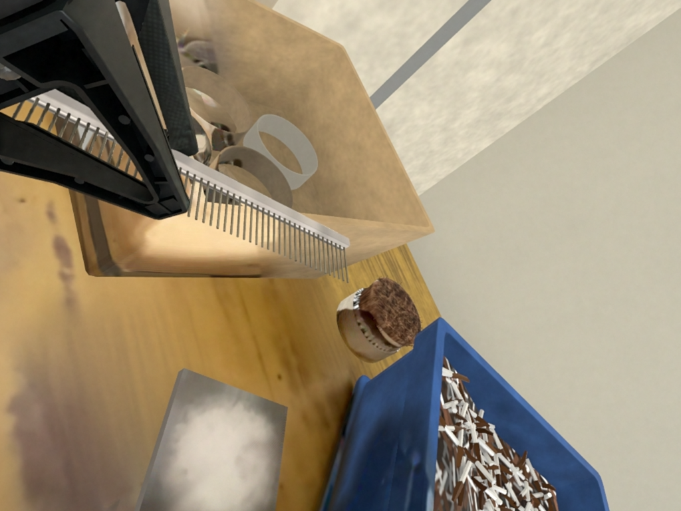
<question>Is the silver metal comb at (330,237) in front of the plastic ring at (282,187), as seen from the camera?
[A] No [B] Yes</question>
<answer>[B] Yes</answer>
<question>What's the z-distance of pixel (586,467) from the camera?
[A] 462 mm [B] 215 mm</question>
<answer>[A] 462 mm</answer>
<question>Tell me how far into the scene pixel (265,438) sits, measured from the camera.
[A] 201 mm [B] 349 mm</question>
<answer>[B] 349 mm</answer>
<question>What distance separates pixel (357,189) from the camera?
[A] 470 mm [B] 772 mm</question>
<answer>[A] 470 mm</answer>
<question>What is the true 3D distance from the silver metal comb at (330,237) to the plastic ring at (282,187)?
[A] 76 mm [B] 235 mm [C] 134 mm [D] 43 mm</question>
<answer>[B] 235 mm</answer>
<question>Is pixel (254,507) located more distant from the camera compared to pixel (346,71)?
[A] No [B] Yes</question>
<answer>[A] No</answer>
